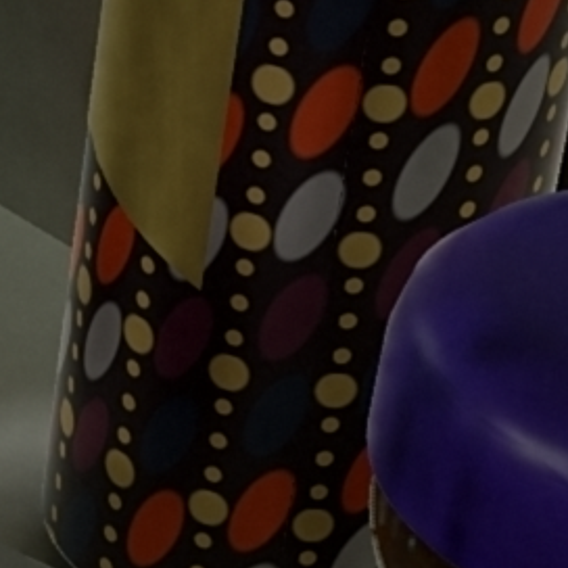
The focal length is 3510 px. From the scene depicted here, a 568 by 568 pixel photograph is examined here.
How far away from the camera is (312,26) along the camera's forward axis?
50.0 cm

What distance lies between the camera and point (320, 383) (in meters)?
0.527

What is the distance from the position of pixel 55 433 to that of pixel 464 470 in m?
0.231

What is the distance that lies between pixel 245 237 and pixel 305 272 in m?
0.010

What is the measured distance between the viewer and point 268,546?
0.540m

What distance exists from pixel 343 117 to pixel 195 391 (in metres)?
0.052

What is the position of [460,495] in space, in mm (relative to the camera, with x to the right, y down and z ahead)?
(17, 21, 341)

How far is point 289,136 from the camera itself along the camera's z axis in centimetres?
50.9

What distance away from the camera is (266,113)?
1.667 feet

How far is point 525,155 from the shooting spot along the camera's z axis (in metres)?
0.524

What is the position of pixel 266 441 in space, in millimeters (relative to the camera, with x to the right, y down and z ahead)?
(-3, 24, 532)

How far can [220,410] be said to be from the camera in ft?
1.743

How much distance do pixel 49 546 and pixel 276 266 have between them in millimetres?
77

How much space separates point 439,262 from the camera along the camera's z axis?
1.175ft

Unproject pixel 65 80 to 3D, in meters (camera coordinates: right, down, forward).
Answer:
(-0.040, -0.038, 0.649)

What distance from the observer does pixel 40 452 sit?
59.3cm
